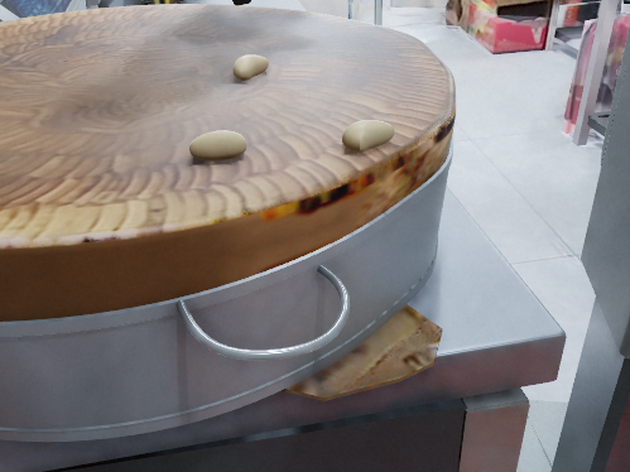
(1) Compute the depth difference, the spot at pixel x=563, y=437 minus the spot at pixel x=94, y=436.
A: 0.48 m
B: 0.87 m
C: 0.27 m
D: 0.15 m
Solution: A
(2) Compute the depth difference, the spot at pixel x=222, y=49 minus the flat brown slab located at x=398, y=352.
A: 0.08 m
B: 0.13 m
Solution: B
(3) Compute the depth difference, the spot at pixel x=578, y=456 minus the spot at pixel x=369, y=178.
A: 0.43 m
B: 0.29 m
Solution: A
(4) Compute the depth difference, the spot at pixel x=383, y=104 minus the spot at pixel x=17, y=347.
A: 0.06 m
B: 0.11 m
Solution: B
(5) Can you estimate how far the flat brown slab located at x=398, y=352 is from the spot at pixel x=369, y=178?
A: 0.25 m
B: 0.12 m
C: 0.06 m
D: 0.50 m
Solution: B
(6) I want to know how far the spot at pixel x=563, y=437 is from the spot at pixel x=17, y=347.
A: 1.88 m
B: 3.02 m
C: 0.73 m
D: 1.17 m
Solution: C
